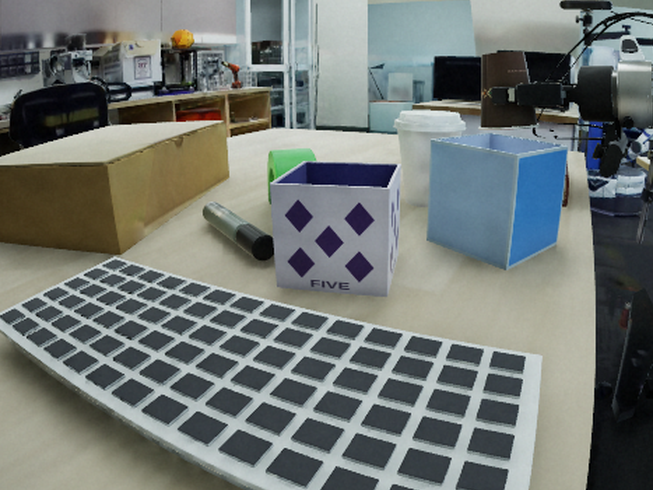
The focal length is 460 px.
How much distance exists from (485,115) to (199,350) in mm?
518

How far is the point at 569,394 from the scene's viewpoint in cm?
19.7

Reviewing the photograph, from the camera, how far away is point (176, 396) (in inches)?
7.18

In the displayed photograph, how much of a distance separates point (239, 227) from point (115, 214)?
11.3cm

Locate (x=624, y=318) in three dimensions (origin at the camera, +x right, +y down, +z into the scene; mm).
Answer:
(1368, 364, 1777)

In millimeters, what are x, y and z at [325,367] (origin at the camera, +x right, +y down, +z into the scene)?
(-1, 55, 200)

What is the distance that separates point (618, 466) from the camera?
1033mm

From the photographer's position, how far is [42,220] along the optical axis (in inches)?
15.36

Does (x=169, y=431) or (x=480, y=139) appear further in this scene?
(x=480, y=139)

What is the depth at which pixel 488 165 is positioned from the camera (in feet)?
1.075

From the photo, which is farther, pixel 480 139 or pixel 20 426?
pixel 480 139

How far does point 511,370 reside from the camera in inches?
7.44

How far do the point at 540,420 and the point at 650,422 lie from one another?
4.833 ft

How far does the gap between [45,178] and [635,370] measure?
167.6cm

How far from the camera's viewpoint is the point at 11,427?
0.176 metres

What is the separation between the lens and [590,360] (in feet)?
0.722
